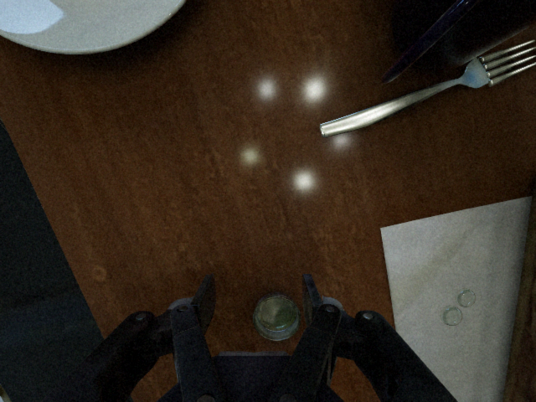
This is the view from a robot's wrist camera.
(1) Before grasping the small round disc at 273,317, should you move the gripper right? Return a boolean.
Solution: True
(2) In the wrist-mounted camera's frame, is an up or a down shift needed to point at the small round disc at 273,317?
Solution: Down in the wrist-cam view.
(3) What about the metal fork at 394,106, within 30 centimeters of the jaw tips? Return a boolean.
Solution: True
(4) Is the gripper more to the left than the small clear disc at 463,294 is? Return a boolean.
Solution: True
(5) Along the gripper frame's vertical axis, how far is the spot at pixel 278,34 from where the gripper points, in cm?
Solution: For the arm to point straight at the spot at pixel 278,34, its up/down shift in the gripper's frame is 19.3 centimeters up.
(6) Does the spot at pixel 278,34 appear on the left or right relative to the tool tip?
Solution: Right.
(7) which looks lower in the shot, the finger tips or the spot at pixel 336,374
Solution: The spot at pixel 336,374 is lower in the shot.
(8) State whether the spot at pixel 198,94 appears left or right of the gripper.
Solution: Left!
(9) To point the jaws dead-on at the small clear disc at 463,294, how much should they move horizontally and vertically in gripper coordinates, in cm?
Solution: Aligning the claw with the small clear disc at 463,294 in the tool frame takes 18.3 centimeters right and 2.9 centimeters down.
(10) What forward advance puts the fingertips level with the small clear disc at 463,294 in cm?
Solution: About 2.9 centimeters along the axis.
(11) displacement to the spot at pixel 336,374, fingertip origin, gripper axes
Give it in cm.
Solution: Move the gripper 7.4 centimeters right, 11.9 centimeters down and 3.2 centimeters forward.
